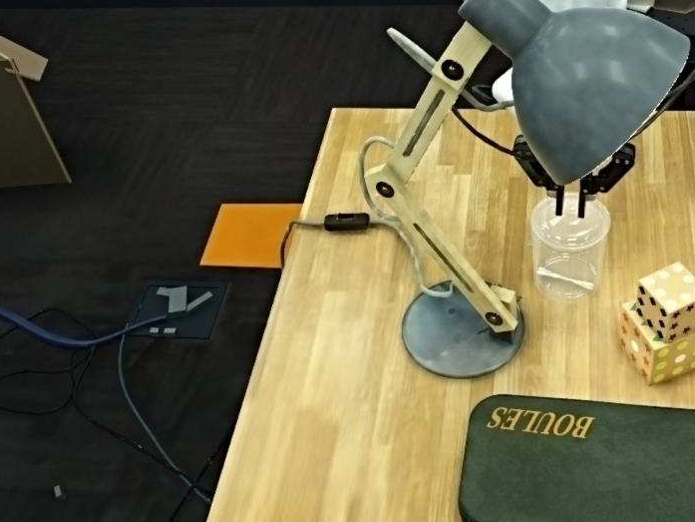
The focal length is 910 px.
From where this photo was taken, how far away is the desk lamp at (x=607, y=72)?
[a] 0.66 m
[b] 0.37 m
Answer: [a]
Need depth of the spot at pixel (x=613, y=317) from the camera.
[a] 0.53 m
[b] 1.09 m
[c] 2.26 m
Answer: [b]
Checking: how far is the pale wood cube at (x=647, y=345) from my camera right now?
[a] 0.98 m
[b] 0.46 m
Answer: [a]
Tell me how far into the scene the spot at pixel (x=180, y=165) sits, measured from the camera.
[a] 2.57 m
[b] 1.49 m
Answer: [a]
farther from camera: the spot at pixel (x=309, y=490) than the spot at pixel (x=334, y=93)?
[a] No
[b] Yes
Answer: [a]
